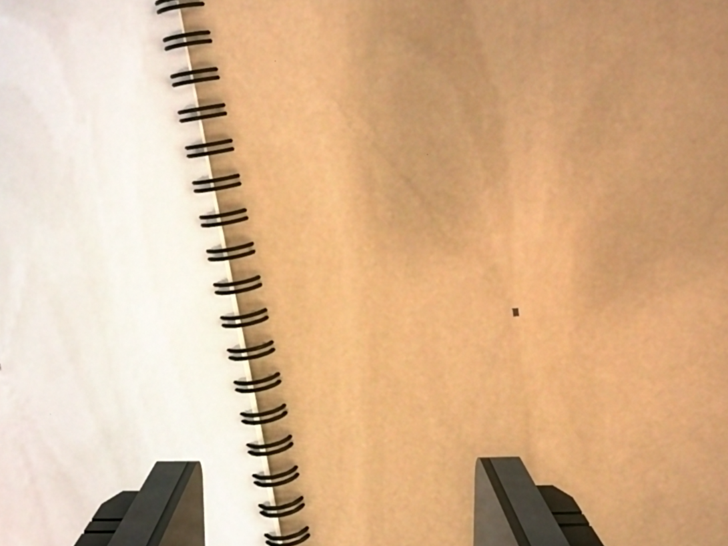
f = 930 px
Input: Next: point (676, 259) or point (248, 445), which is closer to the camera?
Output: point (676, 259)
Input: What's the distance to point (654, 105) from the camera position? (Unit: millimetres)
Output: 197 millimetres
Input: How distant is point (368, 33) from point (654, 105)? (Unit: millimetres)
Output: 65 millimetres
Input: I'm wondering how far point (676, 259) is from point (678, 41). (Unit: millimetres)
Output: 46 millimetres
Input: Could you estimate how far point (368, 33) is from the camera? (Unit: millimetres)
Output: 210 millimetres
